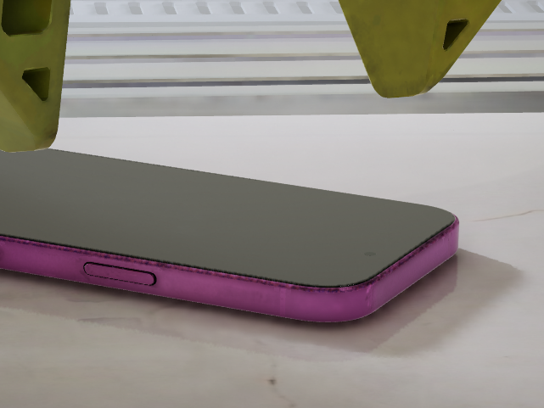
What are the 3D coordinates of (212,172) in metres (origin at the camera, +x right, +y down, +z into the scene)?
(-0.015, -0.008, 0.679)

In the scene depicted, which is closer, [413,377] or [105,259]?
[413,377]

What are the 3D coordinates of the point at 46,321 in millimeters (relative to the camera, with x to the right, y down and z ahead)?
(-48, 25, 564)

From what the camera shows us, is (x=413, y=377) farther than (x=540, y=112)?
No

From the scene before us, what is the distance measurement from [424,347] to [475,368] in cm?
1.6

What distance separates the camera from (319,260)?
0.581 meters

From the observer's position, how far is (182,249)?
1.923ft

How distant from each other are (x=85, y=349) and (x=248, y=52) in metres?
0.269

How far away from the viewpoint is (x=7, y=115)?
458mm

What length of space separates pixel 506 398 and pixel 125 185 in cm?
14.3

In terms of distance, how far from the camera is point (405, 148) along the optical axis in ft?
2.315

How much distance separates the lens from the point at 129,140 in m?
0.708

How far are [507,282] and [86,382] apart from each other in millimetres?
114

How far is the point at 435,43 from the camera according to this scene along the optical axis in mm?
525

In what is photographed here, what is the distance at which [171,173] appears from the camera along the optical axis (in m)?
0.645

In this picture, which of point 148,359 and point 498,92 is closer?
point 148,359

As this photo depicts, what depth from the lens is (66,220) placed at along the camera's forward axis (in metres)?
0.606

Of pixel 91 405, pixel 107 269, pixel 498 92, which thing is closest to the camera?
pixel 91 405

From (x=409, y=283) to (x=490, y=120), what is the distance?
0.517 ft

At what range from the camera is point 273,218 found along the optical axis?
2.004 feet

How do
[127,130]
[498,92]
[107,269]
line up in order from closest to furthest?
[107,269] < [127,130] < [498,92]

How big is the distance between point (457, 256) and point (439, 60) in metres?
0.097

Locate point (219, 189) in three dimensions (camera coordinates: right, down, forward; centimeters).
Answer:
(-1.2, -0.3, 63.3)
